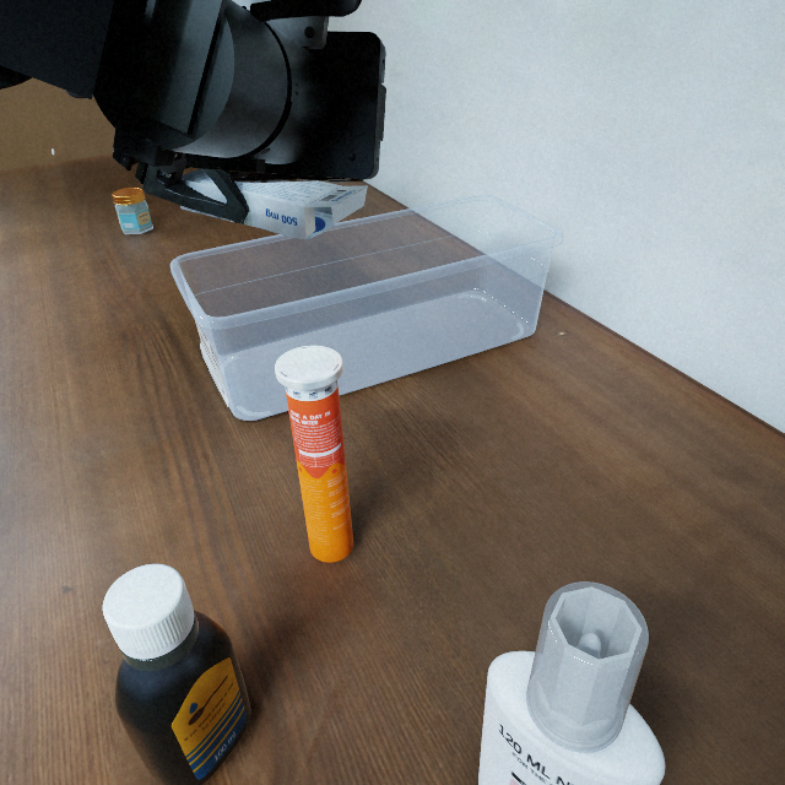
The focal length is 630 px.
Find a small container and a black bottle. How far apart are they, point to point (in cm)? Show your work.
Small container: at (136, 217), depth: about 82.7 cm
Black bottle: at (176, 694), depth: about 24.9 cm
Difference across the image: about 42.8 cm
Depth difference = 82.7 - 24.9 = 57.8 cm
Straight-line distance = sqrt(difference across the image^2 + depth difference^2) = sqrt(42.8^2 + 57.8^2) = 71.9 cm
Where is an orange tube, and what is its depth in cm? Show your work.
Pixel: (326, 487)
Edge pixels: (299, 475), (345, 470)
Size in pixels = sqrt((345 - 299)^2 + (475 - 470)^2) = 46 px
True size: about 2.6 cm
Distance = focal length * true size / size in pixels = 630 * 2.6 / 46 = 35.6 cm
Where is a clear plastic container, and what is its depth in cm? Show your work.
Pixel: (487, 279)
Edge pixels: (201, 341), (549, 268)
Size in pixels = sqrt((549 - 201)^2 + (341 - 268)^2) = 356 px
True size: about 29.8 cm
Distance = focal length * true size / size in pixels = 630 * 29.8 / 356 = 52.7 cm
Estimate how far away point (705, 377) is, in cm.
52.4
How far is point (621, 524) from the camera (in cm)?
40.7
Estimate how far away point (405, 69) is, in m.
0.794
